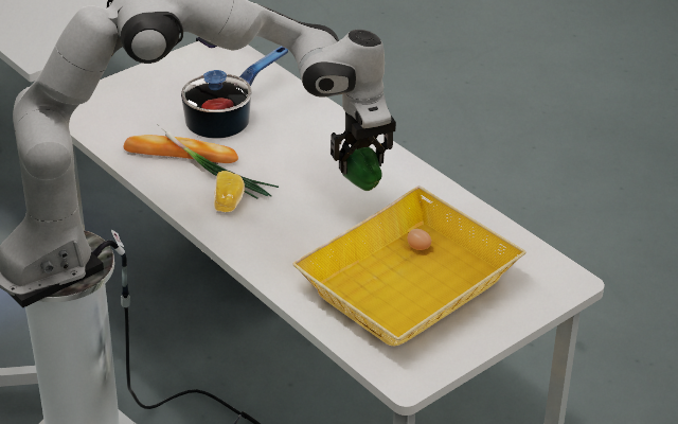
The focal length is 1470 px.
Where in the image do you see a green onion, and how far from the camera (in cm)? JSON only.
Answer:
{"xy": [203, 162], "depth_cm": 350.0}

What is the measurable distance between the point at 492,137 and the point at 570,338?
1787mm

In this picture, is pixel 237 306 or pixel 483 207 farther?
pixel 237 306

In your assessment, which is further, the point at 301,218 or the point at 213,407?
the point at 213,407

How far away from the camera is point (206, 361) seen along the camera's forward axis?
160.24 inches

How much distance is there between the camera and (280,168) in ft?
11.554

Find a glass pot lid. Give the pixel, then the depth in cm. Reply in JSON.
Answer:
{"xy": [202, 95], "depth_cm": 358.9}

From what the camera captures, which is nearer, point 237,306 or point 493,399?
point 493,399

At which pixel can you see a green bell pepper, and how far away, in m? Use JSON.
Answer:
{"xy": [369, 178], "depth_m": 3.210}

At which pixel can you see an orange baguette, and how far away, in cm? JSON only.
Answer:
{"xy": [145, 144], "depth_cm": 353.6}

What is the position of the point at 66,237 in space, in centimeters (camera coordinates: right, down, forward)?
(-58.4, 5.6, 314.1)

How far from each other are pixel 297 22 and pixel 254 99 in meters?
0.674

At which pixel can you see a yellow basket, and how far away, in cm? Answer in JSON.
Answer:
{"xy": [373, 274], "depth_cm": 319.3}

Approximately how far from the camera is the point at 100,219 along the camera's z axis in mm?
4574

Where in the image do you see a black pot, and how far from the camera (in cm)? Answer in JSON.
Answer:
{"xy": [200, 119], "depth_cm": 357.9}

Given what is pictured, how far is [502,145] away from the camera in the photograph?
4.917 m

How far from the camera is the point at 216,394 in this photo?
156.24 inches

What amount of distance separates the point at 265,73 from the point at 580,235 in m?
1.238

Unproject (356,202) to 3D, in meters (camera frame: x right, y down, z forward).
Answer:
(0.041, -0.021, 3.414)

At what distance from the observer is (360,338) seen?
3.045 m

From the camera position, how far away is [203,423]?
3883mm

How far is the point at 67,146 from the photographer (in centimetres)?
295.3

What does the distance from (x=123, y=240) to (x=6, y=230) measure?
367 mm
